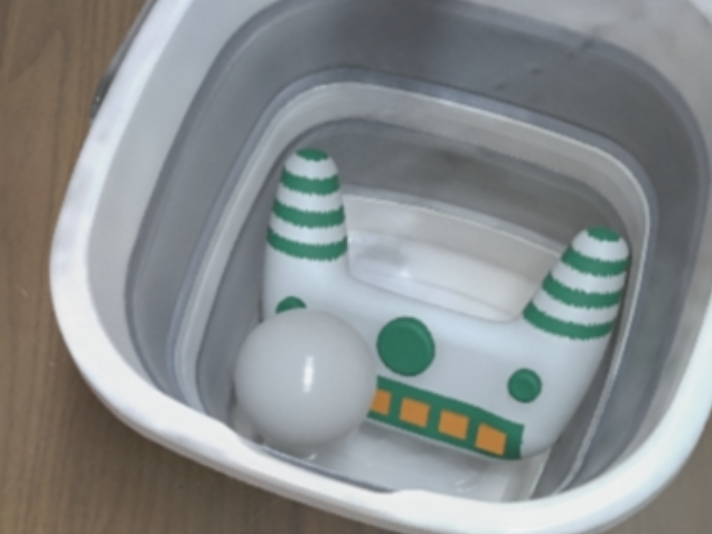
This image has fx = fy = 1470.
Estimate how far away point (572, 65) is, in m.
0.591
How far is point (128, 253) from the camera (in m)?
0.548
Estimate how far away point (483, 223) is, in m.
0.693
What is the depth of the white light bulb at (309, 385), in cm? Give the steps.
Actual span ≈ 5.9 cm
Opposite edges: (265, 319), (345, 438)
Apparent span = √((345 - 265)² + (438 - 319)²) = 143 px
Distance from the camera = focal length · actual span / apparent span = 1470 · 5.9 / 143 = 60.7 cm
